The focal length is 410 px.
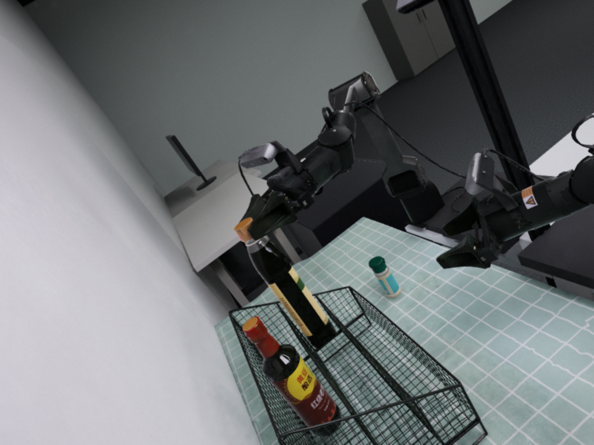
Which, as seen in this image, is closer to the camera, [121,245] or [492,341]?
[492,341]

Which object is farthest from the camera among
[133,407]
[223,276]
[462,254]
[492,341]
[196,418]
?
[223,276]

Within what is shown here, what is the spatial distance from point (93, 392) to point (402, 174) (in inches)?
33.91

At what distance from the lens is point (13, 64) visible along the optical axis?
4.049ft

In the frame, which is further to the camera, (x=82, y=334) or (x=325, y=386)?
(x=325, y=386)

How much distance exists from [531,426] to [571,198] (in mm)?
322

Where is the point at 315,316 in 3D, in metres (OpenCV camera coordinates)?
(0.030, 0.150, 0.659)

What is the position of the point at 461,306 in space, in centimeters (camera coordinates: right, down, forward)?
(33.0, 17.0, 82.9)

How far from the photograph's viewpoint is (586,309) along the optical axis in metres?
0.68

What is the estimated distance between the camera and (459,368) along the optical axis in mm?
715

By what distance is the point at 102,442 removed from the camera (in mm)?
335

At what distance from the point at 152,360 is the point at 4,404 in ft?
1.04

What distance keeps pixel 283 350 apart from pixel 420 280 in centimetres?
44.6

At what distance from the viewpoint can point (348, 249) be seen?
1258 mm

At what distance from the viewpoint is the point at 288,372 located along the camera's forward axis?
63.3cm

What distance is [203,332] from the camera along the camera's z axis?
107.4 centimetres

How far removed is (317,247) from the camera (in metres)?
1.73

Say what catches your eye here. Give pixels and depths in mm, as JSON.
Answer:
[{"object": "small seasoning bottle", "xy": [389, 283], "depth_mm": 941}, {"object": "black wire rack", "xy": [408, 400], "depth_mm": 529}, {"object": "dark vinegar bottle", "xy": [293, 295], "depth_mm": 639}, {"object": "dark soy sauce bottle", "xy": [276, 359], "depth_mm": 636}]
